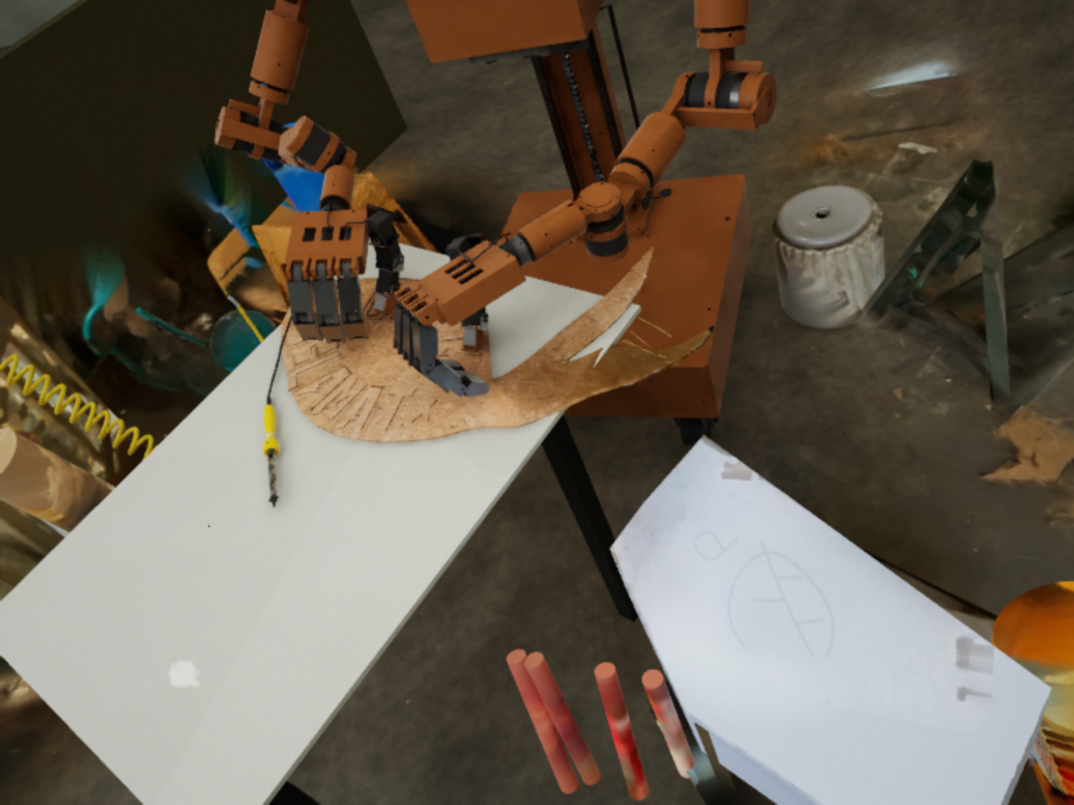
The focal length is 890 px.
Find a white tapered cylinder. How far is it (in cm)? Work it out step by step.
Pixel: (822, 249)
Endpoints: (825, 186), (832, 328)
Apparent span = sqrt((832 - 825)^2 + (328 - 186)^2) = 142 px
Real span: about 33.0 cm
Depth = focal length * real span / apparent span = 890 * 33.0 / 142 = 206.8 cm
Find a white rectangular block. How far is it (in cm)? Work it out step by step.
Pixel: (927, 685)
Endpoints: (627, 525), (1004, 799)
Apparent span = sqrt((1004 - 627)^2 + (799 - 525)^2) = 466 px
Real span: about 51.4 cm
Depth = focal length * real span / apparent span = 890 * 51.4 / 466 = 98.2 cm
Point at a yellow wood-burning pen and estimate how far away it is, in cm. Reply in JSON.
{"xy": [270, 449], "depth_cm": 132.8}
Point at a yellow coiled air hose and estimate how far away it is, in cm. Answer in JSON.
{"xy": [120, 439], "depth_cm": 207.0}
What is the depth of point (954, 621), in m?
0.988
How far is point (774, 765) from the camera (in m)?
0.944
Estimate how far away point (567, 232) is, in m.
1.247
